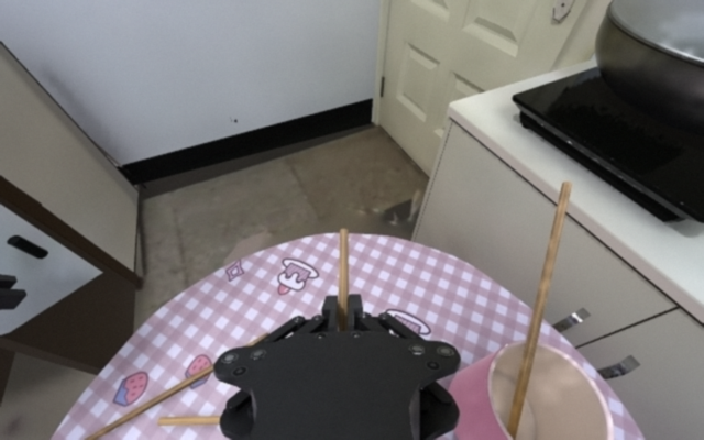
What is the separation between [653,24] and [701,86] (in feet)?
0.35

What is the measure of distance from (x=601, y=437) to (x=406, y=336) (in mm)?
195

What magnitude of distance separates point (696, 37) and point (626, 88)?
6.9cm

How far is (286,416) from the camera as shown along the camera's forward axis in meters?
0.08

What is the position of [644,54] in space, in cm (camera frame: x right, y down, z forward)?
(35.1, -19.9, 34.2)

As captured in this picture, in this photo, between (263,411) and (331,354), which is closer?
(263,411)

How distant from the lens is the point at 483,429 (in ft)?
0.72

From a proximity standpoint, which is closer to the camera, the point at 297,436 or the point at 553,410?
the point at 297,436

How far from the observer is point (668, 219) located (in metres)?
0.34

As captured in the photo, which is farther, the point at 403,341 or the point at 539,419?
the point at 539,419

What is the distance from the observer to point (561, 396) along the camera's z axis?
0.24 meters

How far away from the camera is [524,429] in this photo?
0.914ft

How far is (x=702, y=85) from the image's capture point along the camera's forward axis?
0.31 metres

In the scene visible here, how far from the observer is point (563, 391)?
9.47 inches

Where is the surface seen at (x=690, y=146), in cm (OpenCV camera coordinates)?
(44.2, -9.6, 37.3)

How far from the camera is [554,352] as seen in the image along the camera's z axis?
0.23 meters

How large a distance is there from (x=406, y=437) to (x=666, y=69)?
1.601 ft
